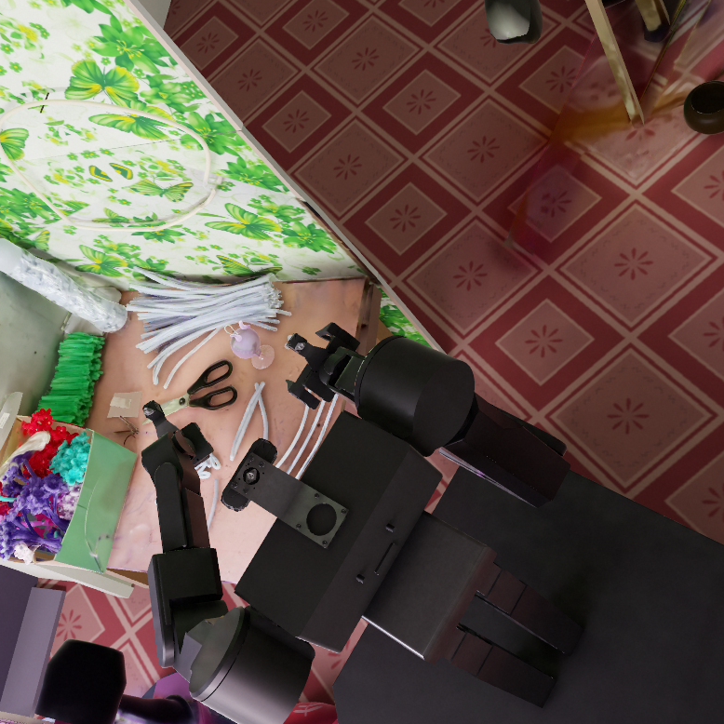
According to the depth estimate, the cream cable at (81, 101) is 149 centimeters from the camera.
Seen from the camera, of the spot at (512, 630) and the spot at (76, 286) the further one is the spot at (76, 286).
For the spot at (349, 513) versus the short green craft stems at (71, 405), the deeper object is the short green craft stems at (71, 405).
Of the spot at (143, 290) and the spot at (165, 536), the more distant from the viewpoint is the spot at (143, 290).
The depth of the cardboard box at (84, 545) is 189 centimeters.
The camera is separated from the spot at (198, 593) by 160 centimeters.
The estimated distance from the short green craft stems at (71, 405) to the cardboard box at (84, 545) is 33 centimeters.
